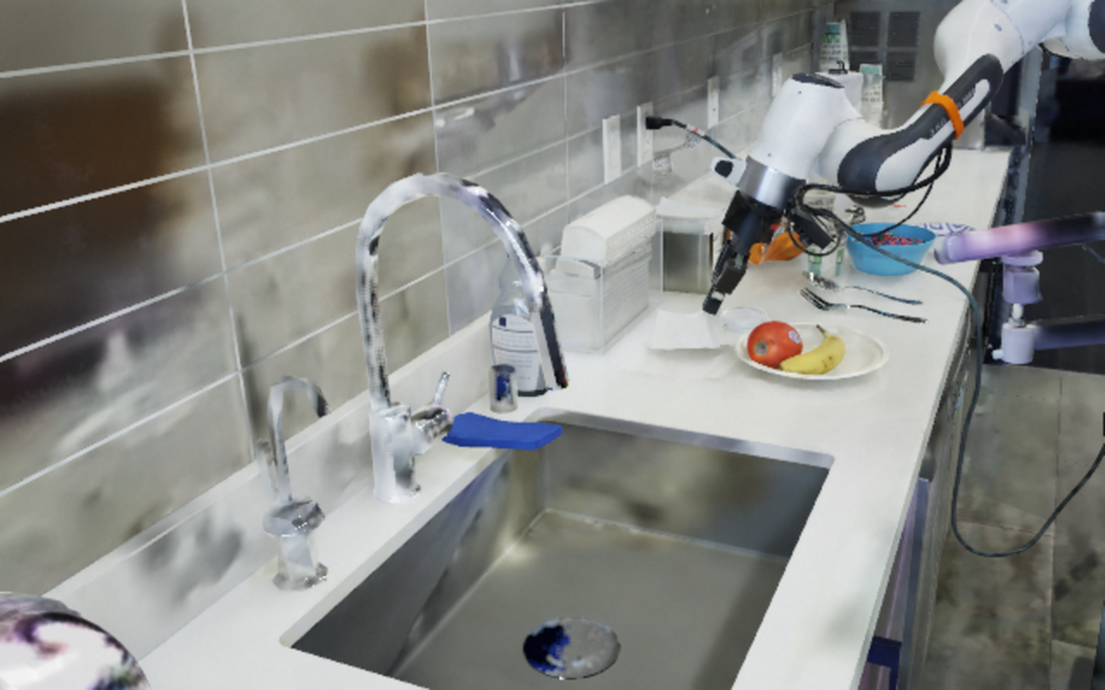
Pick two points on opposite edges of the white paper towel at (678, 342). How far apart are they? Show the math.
Physical span: about 9.3 cm
Opposite edges: (677, 314), (681, 377)
Span in pixels = sqrt((681 - 677)^2 + (377 - 314)^2) = 63 px
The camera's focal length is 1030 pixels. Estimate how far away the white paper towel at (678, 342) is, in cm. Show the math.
Distance = focal length * physical span / span in pixels = 1030 * 9.3 / 63 = 152.0 cm
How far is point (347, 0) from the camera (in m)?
1.110
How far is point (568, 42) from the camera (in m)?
1.622
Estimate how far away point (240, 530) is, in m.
1.029
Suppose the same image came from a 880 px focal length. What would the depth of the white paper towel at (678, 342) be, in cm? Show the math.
Distance = focal length * physical span / span in pixels = 880 * 9.3 / 63 = 129.9 cm
